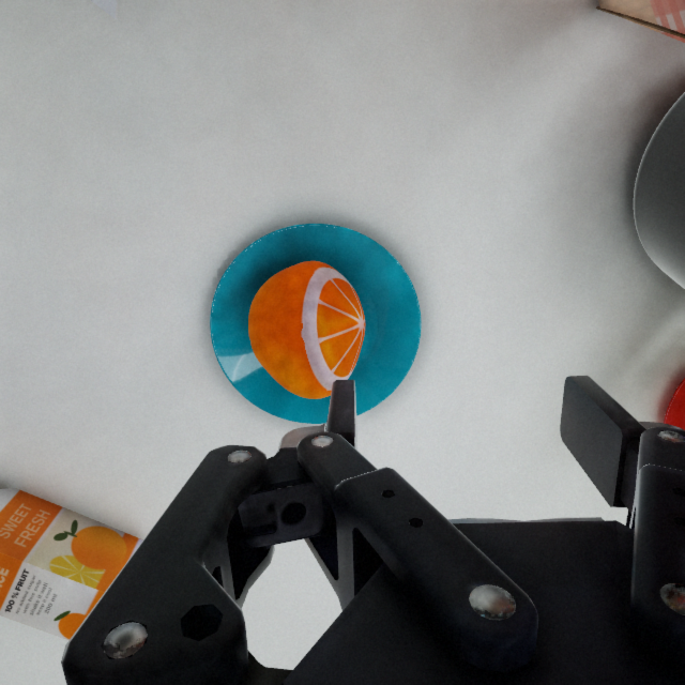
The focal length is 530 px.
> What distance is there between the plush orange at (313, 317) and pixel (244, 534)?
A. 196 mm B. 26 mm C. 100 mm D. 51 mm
C.
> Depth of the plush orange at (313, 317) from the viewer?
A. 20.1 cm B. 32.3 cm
A.
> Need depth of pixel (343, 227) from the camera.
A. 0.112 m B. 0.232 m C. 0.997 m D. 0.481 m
B.
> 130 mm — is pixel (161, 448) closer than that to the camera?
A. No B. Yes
A.
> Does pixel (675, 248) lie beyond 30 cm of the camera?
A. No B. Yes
A.
